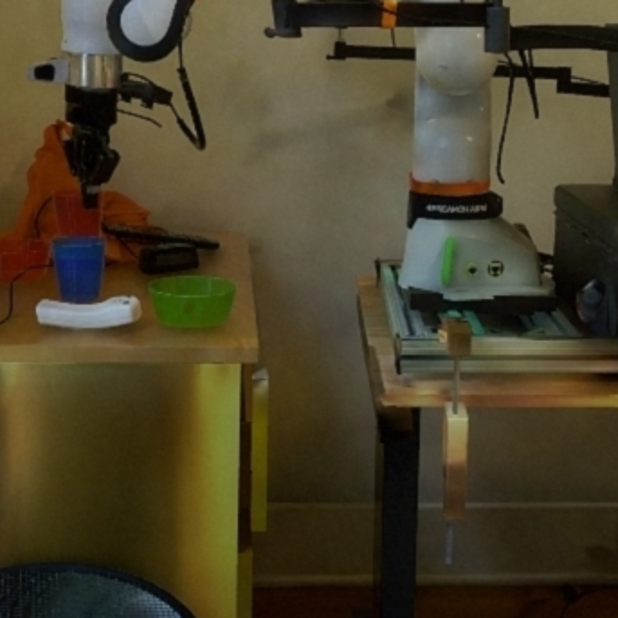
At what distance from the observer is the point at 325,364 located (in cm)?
231.9

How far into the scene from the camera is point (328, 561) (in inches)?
94.94

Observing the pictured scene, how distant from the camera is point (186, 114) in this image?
7.140 ft

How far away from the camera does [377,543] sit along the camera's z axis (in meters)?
1.726

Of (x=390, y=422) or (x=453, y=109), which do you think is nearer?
(x=390, y=422)

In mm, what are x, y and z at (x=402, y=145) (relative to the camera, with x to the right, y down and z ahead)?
(186, -326, 2218)

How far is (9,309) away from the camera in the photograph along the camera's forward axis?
4.960ft

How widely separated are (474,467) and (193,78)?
999 mm

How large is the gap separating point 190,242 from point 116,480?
0.608 m

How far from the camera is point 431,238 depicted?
5.146 ft

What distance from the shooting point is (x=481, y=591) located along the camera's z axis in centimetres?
240.6

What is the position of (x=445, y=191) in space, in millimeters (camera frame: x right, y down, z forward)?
(190, -162, 1548)

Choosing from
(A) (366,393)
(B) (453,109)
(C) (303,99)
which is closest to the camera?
(B) (453,109)

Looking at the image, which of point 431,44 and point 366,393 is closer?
point 431,44

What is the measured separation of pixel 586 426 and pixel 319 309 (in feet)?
2.057

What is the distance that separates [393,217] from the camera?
2.253 meters

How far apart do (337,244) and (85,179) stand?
73.6 centimetres
